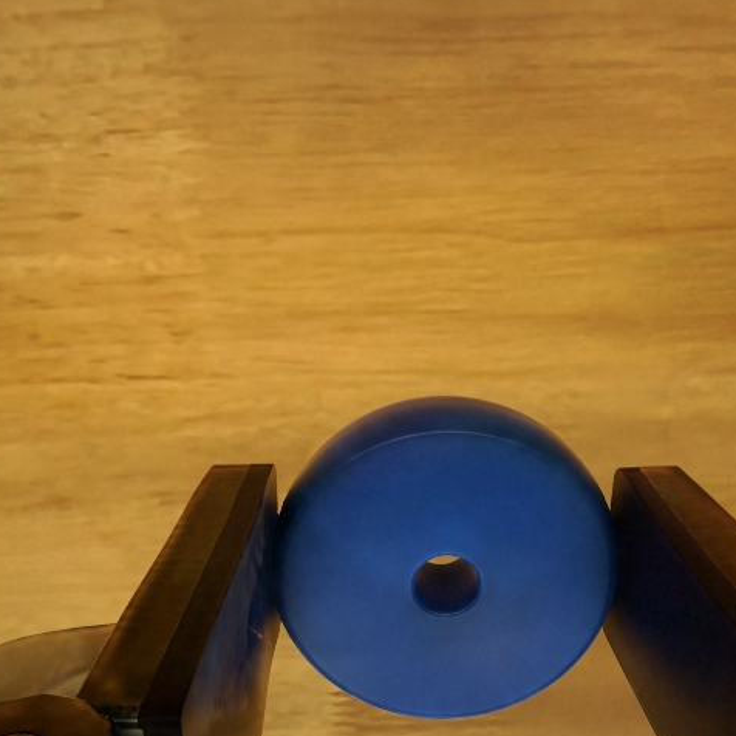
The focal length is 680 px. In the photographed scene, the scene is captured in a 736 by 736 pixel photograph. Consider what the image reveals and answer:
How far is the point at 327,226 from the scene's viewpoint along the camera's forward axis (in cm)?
13.9

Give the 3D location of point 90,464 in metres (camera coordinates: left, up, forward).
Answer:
(0.063, -0.022, 0.155)

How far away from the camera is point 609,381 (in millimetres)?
148

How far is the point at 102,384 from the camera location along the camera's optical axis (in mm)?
149

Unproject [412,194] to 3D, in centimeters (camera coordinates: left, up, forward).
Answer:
(-0.9, 3.5, 13.7)

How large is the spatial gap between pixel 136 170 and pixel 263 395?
2.07 inches

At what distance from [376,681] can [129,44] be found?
0.394ft

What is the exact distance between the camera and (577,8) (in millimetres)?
127

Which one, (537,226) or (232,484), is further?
(537,226)

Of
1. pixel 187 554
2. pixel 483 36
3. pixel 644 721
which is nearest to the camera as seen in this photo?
pixel 187 554

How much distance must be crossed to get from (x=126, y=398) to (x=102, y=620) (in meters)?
0.06

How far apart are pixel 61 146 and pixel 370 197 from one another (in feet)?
0.20

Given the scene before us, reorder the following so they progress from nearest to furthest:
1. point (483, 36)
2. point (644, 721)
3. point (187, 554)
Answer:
point (187, 554), point (483, 36), point (644, 721)

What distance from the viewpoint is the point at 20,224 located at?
0.14 meters

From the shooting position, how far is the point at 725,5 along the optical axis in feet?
0.42

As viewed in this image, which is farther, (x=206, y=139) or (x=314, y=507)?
(x=206, y=139)

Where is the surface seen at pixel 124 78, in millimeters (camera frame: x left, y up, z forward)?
(47, 56, 132)

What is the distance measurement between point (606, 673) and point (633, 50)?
5.66 inches

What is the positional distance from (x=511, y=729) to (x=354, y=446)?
0.14 meters

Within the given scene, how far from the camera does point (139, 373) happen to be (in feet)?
0.49

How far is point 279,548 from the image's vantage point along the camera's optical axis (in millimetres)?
72

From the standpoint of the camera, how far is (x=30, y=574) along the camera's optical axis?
0.534ft
